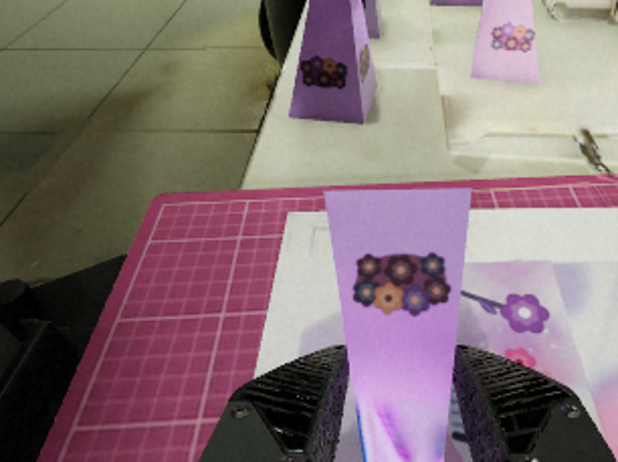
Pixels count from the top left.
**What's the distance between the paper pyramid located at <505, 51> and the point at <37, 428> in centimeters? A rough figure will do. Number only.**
71

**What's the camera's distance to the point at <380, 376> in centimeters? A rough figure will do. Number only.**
15

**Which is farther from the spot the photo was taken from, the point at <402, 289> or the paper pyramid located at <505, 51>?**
paper pyramid located at <505, 51>

